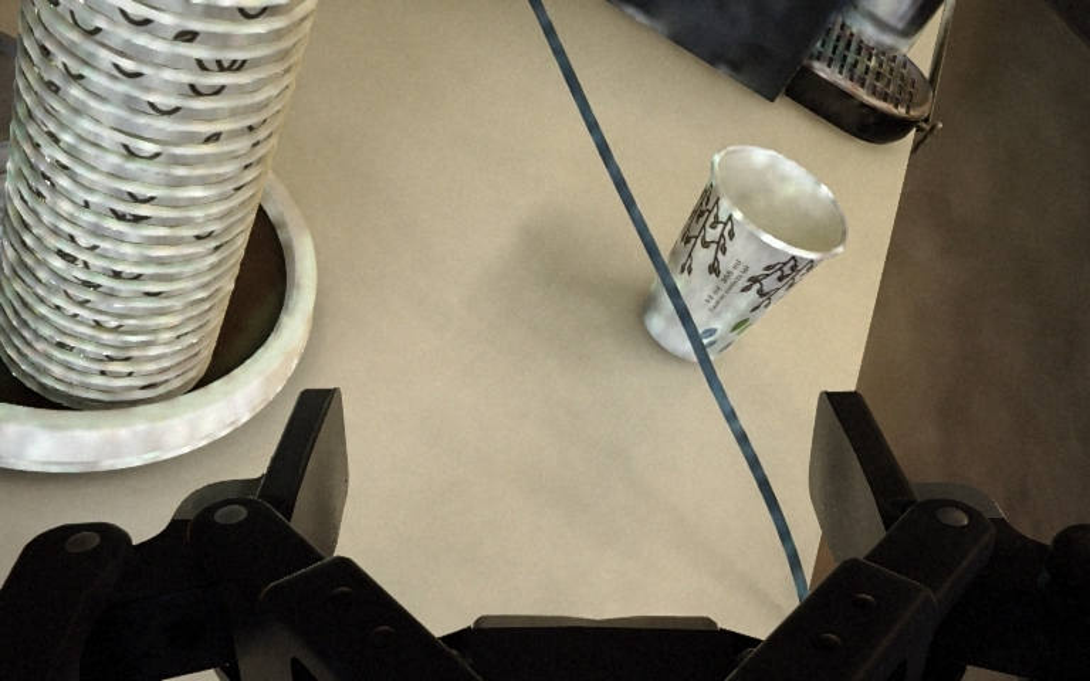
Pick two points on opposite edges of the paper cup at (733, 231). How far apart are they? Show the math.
Physical size: about 7.4 cm
Opposite edges: (701, 194), (786, 293)
Size in pixels = sqrt((786 - 701)^2 + (293 - 194)^2) = 130 px
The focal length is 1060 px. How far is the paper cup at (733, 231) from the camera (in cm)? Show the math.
Distance = focal length * physical size / size in pixels = 1060 * 7.4 / 130 = 60.3 cm
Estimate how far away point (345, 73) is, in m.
0.699
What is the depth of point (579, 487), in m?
0.550
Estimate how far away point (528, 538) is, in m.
0.515
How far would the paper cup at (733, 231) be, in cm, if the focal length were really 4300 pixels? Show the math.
Distance = focal length * physical size / size in pixels = 4300 * 7.4 / 130 = 244.8 cm
